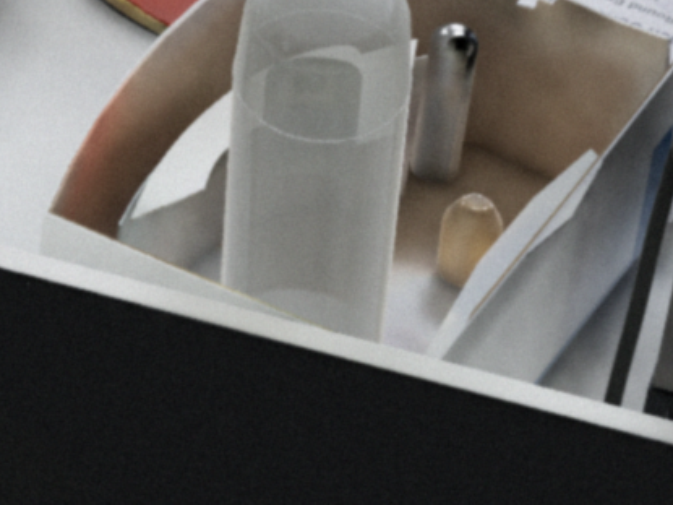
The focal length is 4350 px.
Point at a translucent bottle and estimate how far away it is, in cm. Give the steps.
Pixel: (349, 70)
Endpoints: (230, 133), (403, 152)
Size in the image = √((403 - 230)² + (152 - 133)²) = 174 px
True size ≈ 8.3 cm
Distance from the camera = focal length · true size / size in the image = 4350 · 8.3 / 174 = 207.5 cm
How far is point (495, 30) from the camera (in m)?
2.30
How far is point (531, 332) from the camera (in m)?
2.15
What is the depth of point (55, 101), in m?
2.35
